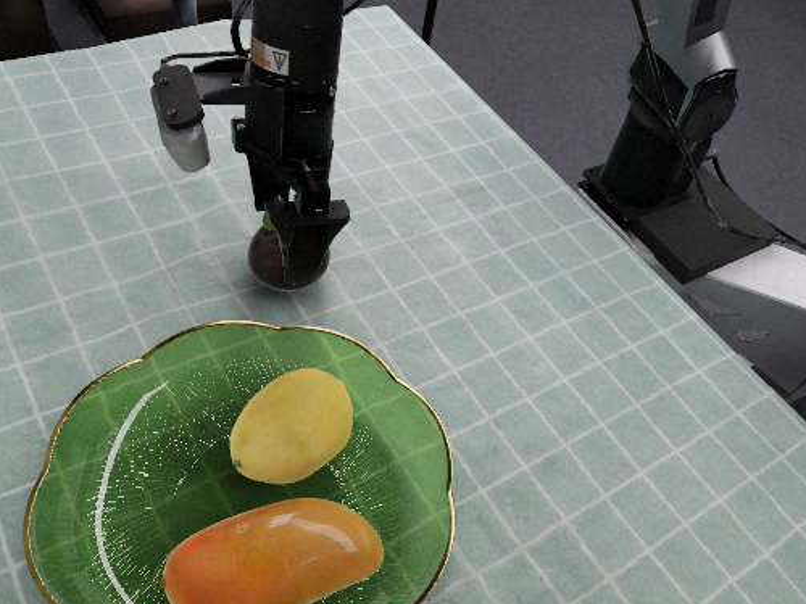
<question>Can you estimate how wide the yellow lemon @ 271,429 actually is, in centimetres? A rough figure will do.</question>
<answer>8 cm</answer>
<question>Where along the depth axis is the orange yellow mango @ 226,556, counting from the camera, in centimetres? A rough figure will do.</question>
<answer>39 cm</answer>
